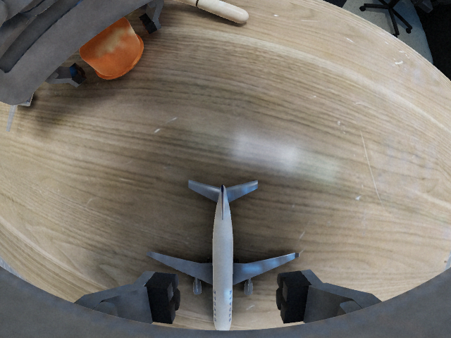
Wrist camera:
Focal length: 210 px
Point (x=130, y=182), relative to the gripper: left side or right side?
Left
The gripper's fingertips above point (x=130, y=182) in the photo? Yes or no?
No
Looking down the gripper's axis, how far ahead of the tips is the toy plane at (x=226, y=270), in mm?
Around 58 mm
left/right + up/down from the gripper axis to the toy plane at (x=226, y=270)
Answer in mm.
Left: 1 mm and down: 18 mm
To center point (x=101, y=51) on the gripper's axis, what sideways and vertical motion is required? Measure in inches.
Left: 4.4 in and up: 6.3 in
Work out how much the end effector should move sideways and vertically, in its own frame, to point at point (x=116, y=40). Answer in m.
Left: 0.097 m and up: 0.169 m
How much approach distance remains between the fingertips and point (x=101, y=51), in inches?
Around 1.8 in
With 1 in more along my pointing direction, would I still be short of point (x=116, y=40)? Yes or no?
Yes
